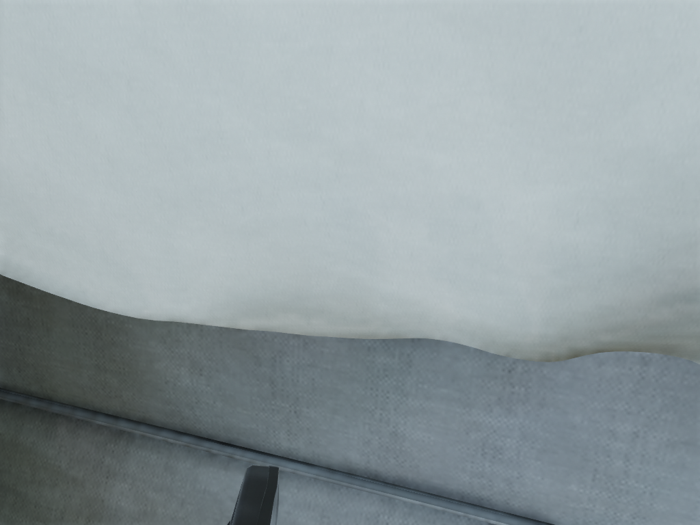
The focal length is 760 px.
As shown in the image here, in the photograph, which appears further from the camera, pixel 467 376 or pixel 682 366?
pixel 467 376

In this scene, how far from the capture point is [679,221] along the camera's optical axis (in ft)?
0.431

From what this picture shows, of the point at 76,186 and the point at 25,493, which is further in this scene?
the point at 25,493

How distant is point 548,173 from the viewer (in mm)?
135

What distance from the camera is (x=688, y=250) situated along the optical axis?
0.134m

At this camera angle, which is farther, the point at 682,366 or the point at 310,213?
the point at 682,366

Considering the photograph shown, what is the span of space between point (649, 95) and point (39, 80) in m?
0.120

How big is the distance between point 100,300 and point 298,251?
0.221 ft

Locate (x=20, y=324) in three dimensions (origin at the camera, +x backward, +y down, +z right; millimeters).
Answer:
(-331, 27, -143)

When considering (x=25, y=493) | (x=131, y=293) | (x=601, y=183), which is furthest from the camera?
(x=25, y=493)

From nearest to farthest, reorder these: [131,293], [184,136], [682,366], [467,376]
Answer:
[184,136] → [131,293] → [682,366] → [467,376]

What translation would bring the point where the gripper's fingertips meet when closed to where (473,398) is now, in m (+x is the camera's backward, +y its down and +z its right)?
(-0.106, -0.004, 0.016)

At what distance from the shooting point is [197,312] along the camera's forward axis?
0.631ft

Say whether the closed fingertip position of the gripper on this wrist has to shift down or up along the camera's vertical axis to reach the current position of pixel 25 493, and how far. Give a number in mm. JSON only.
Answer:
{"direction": "down", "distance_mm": 53}

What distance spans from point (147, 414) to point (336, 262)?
0.195 m

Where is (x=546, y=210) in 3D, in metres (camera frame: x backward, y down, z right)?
(-0.139, -0.009, 0.036)

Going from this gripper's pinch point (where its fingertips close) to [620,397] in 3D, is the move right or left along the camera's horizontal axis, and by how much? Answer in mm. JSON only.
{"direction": "right", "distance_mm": 61}

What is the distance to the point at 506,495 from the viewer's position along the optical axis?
28.4cm

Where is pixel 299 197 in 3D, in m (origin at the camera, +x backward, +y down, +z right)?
(-0.158, -0.014, -0.011)

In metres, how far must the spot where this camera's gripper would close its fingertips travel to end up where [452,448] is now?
0.119

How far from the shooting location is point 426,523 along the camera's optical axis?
29.8cm

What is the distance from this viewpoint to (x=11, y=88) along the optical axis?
164mm

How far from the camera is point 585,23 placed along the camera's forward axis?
0.396 ft

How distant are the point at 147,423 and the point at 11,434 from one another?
71mm

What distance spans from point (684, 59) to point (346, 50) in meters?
0.056

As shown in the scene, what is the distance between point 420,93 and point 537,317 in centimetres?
5.3

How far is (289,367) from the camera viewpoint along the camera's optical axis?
0.962 ft
